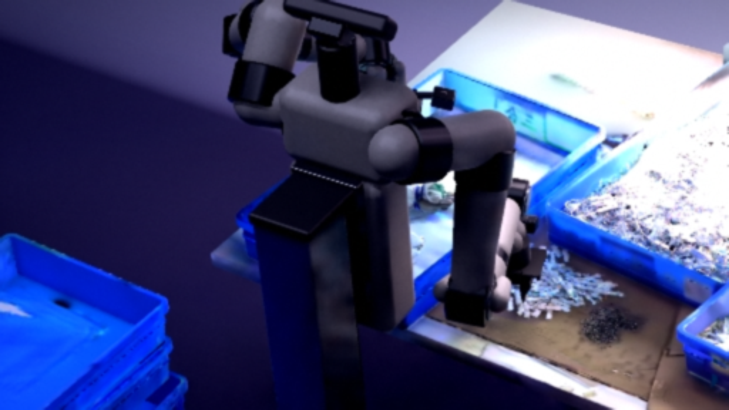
(1) From the camera's viewpoint, is the blue bin at x=685, y=107 closer in than the spot at x=459, y=261? (Y/N)
Solution: N.
(2) the depth at the spot at x=86, y=306? I need it in metres.
Solution: About 3.46 metres.
(3) How far apart are the brown cardboard sheet at x=644, y=355 and the blue bin at x=685, y=107 in real space, point to point? I need it in metres.
Solution: It comes to 0.69 metres.
(4) how far away is the spot at x=322, y=135 from the camera in this shot
I need it in metres.
Solution: I'd estimate 2.80 metres.
